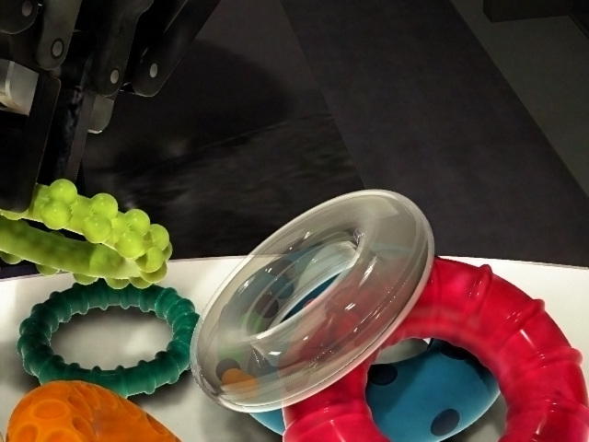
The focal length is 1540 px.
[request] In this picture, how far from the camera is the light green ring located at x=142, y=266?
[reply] 17.0 inches
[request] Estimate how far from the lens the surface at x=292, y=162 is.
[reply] 33.3 inches
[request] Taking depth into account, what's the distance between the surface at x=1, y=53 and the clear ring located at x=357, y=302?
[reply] 4.6 inches
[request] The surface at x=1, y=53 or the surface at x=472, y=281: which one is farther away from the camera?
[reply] The surface at x=472, y=281
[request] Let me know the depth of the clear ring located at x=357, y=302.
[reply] 16.6 inches
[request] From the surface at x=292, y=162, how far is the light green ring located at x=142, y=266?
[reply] 16.4 inches
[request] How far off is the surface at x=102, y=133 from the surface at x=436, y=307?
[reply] 17.7 inches
